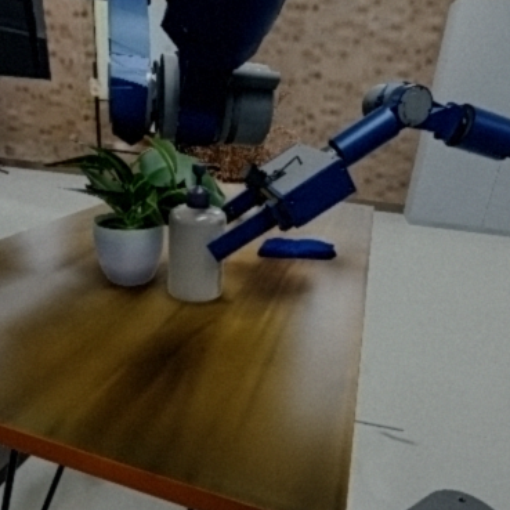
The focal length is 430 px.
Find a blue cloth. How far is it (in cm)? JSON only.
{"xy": [307, 249], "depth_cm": 74.5}
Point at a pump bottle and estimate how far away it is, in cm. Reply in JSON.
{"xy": [203, 227], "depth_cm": 52.9}
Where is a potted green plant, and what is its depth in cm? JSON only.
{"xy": [165, 173], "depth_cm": 56.1}
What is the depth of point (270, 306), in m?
0.58
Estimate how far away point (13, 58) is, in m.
1.02
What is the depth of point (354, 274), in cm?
70.4
